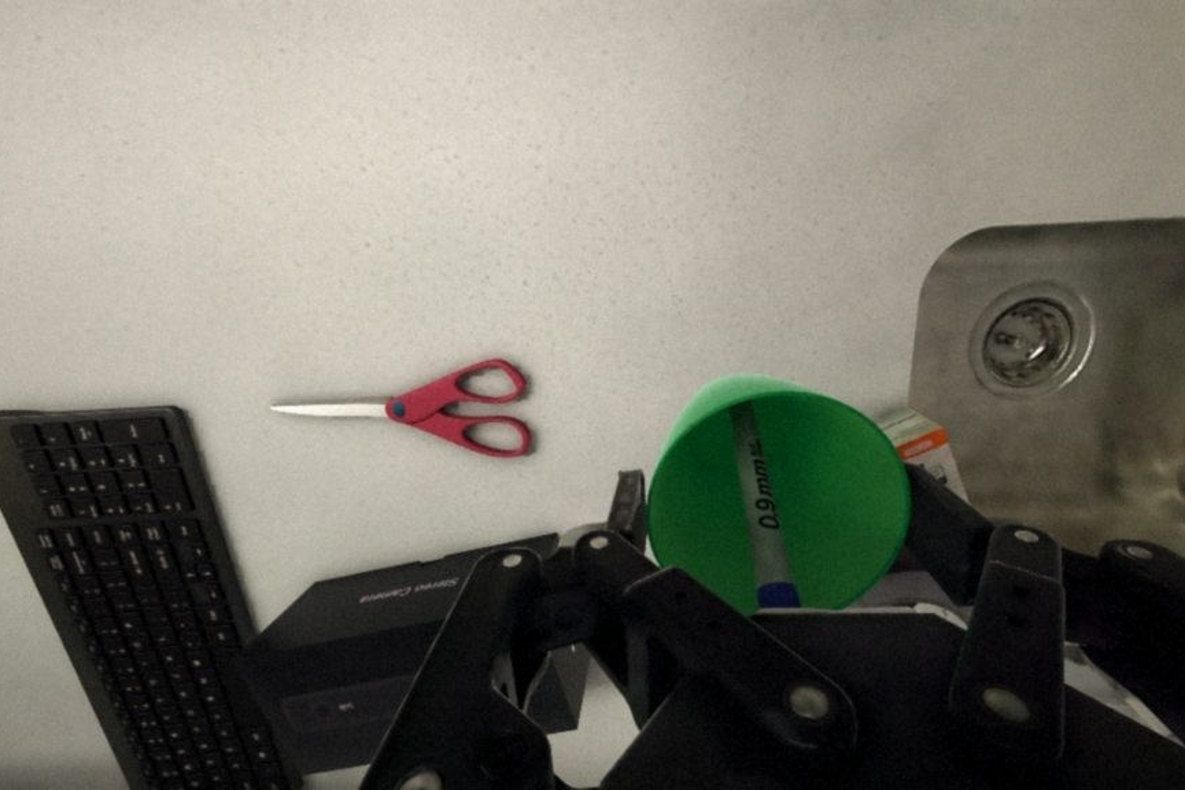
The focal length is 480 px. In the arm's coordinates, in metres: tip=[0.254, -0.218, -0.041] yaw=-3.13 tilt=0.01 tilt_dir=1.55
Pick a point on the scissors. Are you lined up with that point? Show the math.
Scissors: at (423, 405)
Going straight down, the gripper lands at: (757, 471)
Error right in the picture ≈ -0.197 m
Error up in the picture ≈ -0.017 m (as if seen from straight overhead; perspective puts the point's pixel above the landing spot)
Picture right, in the arm's axes = (cos(yaw), sin(yaw)) = (cos(-3.13), sin(-3.13)) = (-1.000, -0.012)
Picture up, in the arm's axes = (-sin(yaw), cos(yaw)) = (0.012, -1.000)
Move = error right × picture right + error up × picture up = -0.197 × (-1.000, -0.012) + (-0.017) × (0.012, -1.000) = (0.197, 0.019) m
Goal = tip + move = (0.254, -0.218) + (0.197, 0.019) = (0.451, -0.199) m
Length of the move = √(0.197² + 0.019²) = 0.198 m
Lined up (within 0.02 m)? 0.198 ≥ 0.02, so no
